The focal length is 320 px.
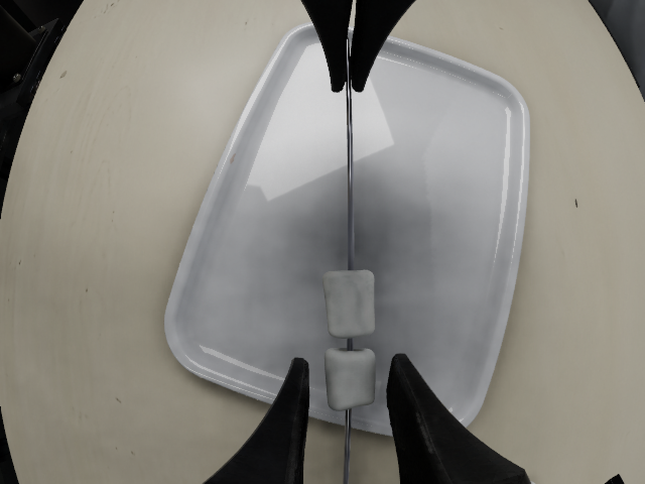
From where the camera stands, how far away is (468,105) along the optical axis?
7.93 inches

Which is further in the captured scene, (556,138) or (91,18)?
(91,18)

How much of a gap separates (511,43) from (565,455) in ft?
1.17

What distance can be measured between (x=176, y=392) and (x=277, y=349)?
0.07 meters

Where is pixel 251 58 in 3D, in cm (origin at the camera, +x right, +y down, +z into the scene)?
(-5.4, -13.9, 21.3)

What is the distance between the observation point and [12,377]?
0.537 feet

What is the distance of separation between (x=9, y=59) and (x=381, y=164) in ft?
1.25

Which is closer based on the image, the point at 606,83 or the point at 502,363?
the point at 502,363

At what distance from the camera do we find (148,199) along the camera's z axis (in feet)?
0.63

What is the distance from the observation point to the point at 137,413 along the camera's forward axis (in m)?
0.17

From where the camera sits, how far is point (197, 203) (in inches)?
7.53

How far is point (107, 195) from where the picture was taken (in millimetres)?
192

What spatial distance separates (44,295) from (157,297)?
0.11 meters

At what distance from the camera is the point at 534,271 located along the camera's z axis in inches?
7.24

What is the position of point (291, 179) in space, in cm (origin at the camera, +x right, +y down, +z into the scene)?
(-1.8, -3.7, 18.9)

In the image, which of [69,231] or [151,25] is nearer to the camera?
[69,231]

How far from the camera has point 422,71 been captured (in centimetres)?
20.7

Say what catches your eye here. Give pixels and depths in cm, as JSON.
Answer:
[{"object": "metal skewer", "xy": [352, 248], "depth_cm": 12.5}]
